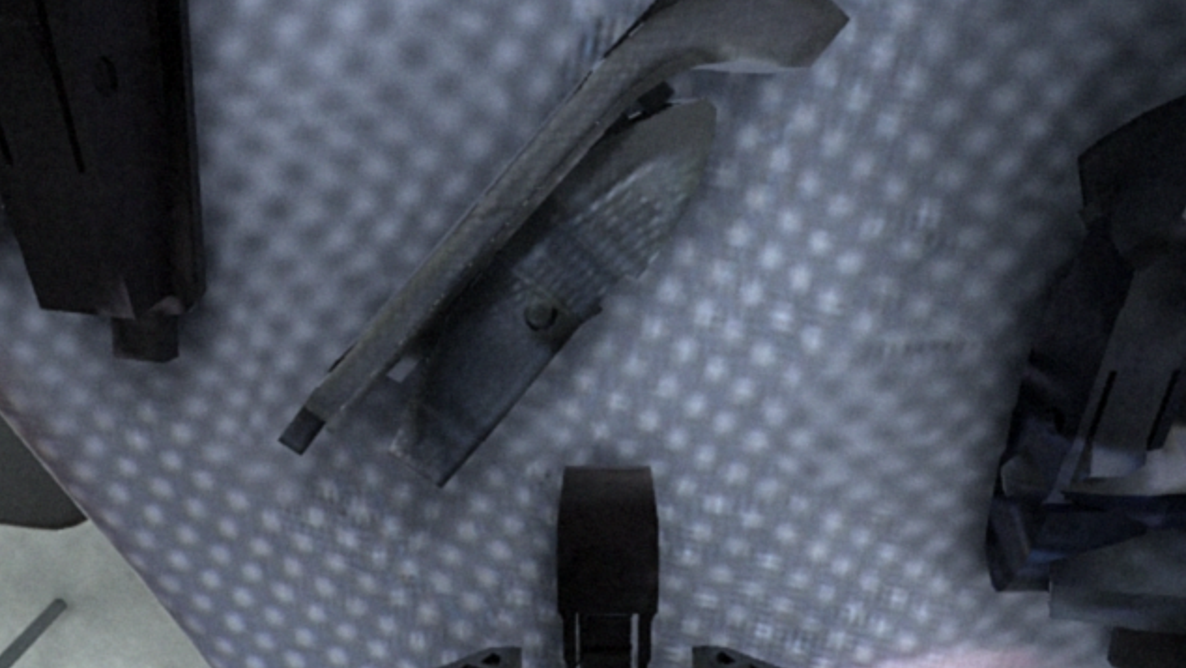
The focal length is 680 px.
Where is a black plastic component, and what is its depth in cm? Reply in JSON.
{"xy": [593, 504], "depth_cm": 9.1}
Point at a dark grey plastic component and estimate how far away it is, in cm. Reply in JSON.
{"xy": [618, 180], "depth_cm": 7.1}
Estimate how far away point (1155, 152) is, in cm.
7.1
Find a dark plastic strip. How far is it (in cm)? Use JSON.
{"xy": [644, 55], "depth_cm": 6.6}
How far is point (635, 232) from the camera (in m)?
0.073
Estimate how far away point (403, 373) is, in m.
0.080
